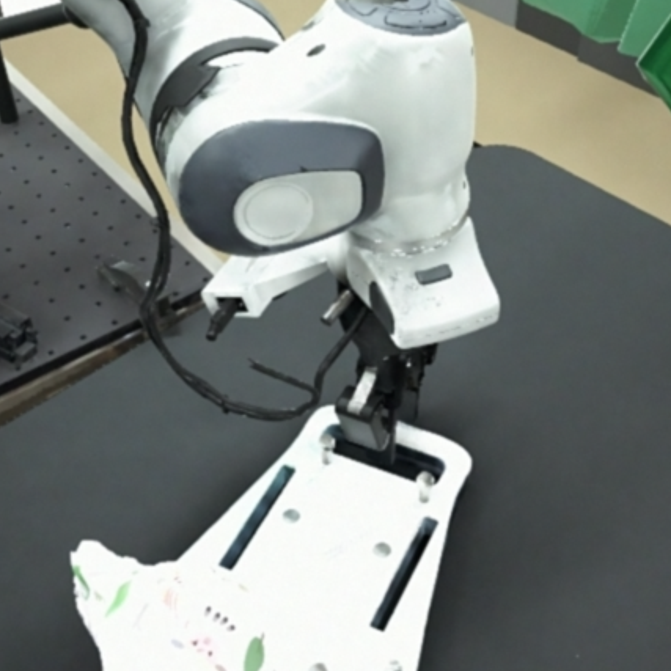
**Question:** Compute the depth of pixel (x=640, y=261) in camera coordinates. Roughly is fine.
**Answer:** Approximately 96 cm.

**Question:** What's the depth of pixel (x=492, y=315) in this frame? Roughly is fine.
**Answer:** Approximately 61 cm.

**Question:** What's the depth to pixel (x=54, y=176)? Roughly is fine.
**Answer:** Approximately 108 cm.

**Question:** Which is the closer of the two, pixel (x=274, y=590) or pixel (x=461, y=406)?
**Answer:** Pixel (x=274, y=590).

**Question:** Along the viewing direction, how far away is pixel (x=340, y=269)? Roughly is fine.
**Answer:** Approximately 65 cm.

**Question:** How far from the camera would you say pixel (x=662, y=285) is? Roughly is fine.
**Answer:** Approximately 94 cm.

